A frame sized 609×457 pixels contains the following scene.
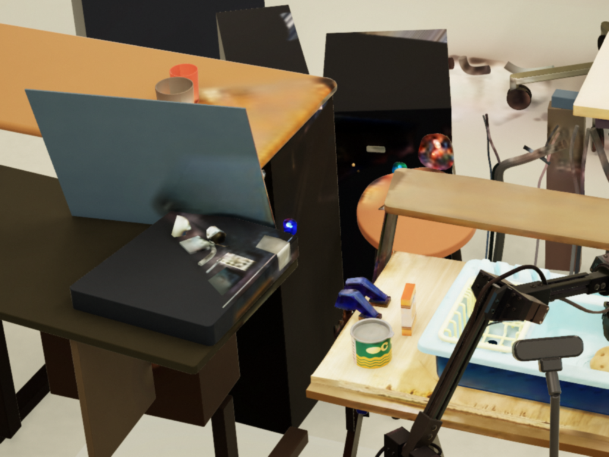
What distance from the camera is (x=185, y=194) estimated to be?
10.637ft

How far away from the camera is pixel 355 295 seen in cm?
284.4

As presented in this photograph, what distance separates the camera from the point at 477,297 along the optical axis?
7.751 feet

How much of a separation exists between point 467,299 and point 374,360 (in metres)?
0.176

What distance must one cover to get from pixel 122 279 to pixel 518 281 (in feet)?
2.428

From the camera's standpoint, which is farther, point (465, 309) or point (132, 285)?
point (132, 285)

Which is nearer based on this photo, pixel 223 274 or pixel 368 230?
pixel 223 274

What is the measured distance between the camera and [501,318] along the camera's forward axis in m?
2.370

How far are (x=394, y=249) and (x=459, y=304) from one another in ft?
2.853

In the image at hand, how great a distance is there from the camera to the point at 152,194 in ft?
10.715

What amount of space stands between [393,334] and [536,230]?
1.097 feet

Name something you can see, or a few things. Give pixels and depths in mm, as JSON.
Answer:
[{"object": "green can", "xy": [377, 353], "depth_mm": 2729}, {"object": "yellow dish rack", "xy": [453, 309], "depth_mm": 2715}, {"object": "blue-gray panel", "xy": [222, 216], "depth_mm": 3261}]

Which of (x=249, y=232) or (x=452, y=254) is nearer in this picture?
(x=249, y=232)

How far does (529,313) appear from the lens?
2.359 meters

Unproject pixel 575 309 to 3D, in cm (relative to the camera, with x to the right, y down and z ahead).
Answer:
(42.9, 12.8, 273.4)

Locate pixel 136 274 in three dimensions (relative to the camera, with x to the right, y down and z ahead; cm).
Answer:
(-30.2, 8.3, 310.9)

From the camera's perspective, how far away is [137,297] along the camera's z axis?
9.997ft

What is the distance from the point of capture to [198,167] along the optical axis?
10.412 feet
